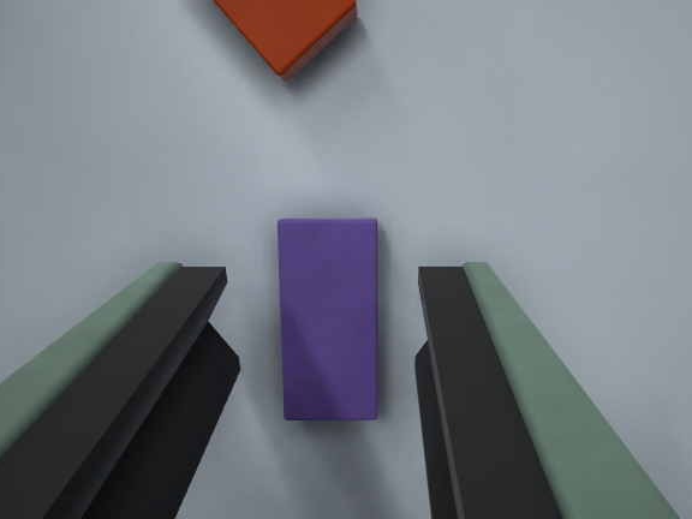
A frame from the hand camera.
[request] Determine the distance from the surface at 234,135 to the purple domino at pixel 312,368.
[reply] 52 mm
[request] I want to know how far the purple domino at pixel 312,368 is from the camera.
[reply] 100 mm
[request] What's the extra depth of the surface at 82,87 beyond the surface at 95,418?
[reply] 53 mm
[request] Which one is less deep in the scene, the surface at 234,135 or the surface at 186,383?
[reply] The surface at 186,383
